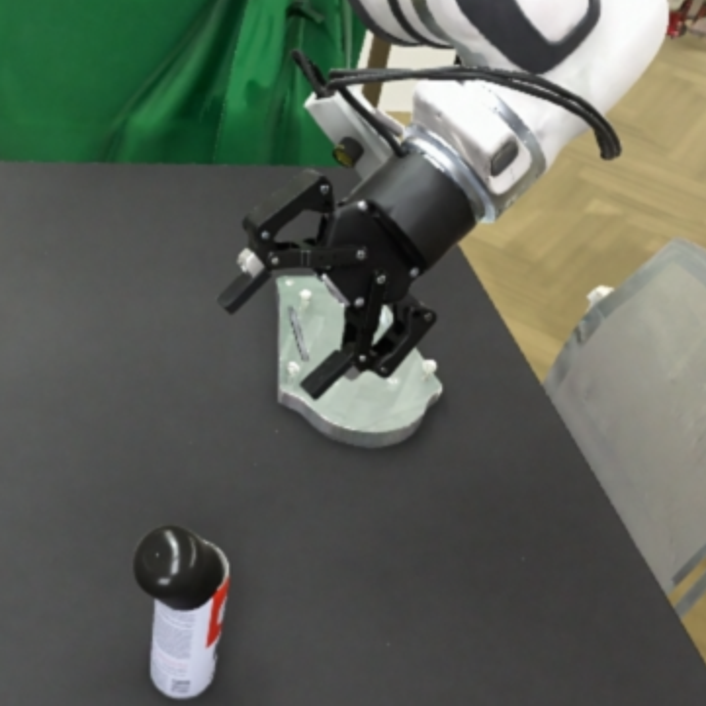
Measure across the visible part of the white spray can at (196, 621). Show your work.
Actual span: about 5.0 cm
Endpoints: (154, 614), (220, 625)
Span in the image = sqrt((220 - 154)^2 + (625 - 614)^2) = 67 px
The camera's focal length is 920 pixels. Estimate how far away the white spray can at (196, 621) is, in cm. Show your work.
Depth = focal length * actual span / span in the image = 920 * 5.0 / 67 = 68.7 cm
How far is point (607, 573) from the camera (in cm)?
89.4
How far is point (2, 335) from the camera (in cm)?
104.3
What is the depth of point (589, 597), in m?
0.871
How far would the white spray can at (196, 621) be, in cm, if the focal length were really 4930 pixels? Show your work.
Depth = focal length * actual span / span in the image = 4930 * 5.0 / 67 = 367.9 cm
